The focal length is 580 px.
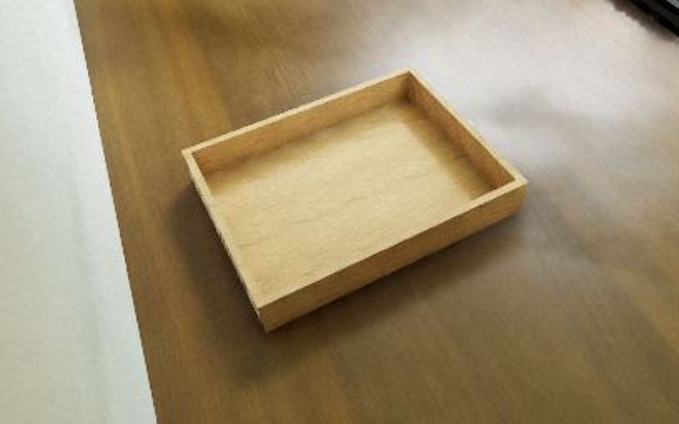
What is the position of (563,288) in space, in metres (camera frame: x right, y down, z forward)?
(0.208, 0.071, 0.532)

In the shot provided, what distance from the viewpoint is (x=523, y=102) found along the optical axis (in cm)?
70.0

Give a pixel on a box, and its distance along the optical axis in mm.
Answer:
(307,241), 583 mm

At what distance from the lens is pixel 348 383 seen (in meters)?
0.490

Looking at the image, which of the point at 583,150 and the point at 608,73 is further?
the point at 608,73

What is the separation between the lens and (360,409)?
475 mm

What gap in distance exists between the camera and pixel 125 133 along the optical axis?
0.713 meters

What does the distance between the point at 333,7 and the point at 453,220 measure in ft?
1.507

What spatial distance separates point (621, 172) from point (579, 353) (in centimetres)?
23.0

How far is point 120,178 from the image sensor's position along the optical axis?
26.18 inches

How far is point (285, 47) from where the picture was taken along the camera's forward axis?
0.806 m

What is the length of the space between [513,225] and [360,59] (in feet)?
1.075

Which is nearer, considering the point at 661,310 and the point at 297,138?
the point at 661,310

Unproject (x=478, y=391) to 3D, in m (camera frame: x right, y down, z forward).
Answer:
(0.115, 0.148, 0.476)

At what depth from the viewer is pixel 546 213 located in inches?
23.19

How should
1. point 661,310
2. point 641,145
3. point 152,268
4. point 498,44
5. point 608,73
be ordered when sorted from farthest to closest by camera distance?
point 498,44 → point 608,73 → point 641,145 → point 152,268 → point 661,310

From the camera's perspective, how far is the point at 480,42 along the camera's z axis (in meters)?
0.784

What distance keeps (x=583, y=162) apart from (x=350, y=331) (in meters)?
0.325
